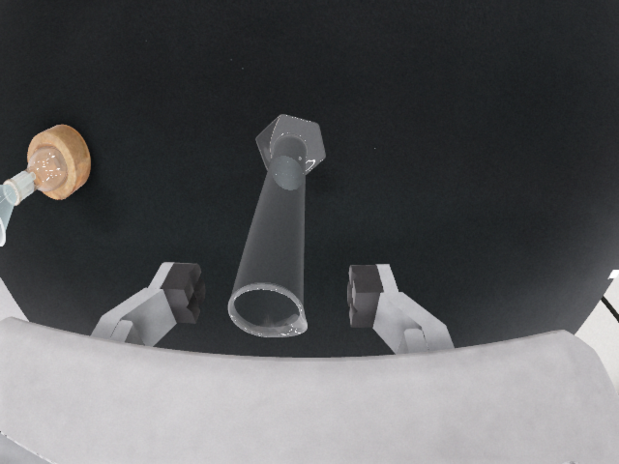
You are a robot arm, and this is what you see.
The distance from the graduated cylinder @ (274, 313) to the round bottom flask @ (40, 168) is 281 millimetres.
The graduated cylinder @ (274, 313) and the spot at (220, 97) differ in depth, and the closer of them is the graduated cylinder @ (274, 313).
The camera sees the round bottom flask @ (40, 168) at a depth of 213 millimetres.
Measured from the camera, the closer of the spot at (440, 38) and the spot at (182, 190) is the spot at (440, 38).
